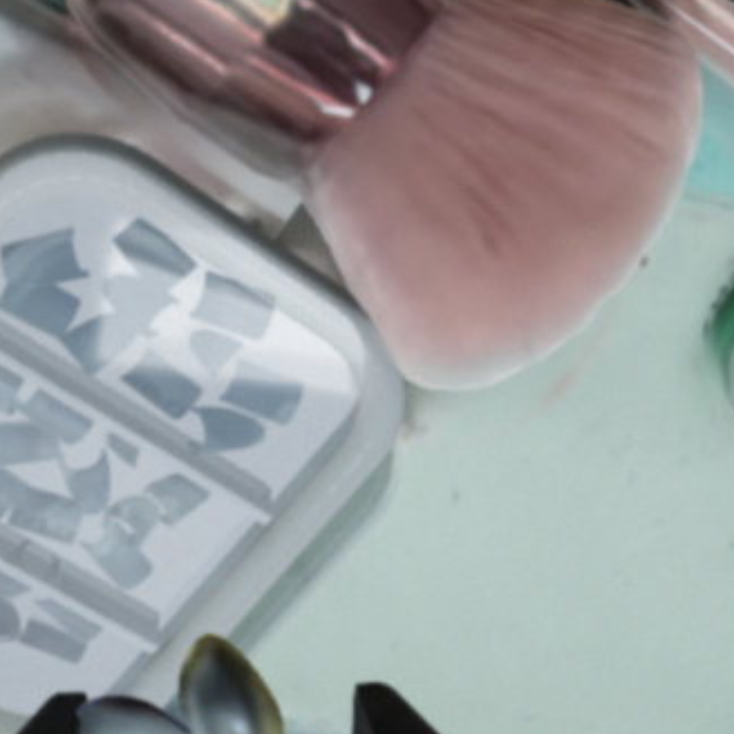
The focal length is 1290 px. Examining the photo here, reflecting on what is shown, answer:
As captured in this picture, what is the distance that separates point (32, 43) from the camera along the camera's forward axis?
17.0cm

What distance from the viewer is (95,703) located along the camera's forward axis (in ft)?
0.333

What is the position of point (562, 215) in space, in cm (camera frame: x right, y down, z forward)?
(2.2, -1.7, 15.0)

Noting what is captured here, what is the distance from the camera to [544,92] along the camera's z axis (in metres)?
0.152

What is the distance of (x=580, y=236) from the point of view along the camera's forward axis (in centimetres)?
15.0

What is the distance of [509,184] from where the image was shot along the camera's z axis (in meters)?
0.150

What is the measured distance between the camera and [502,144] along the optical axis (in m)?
0.151

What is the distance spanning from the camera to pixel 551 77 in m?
0.152

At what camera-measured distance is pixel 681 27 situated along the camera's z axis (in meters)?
0.179
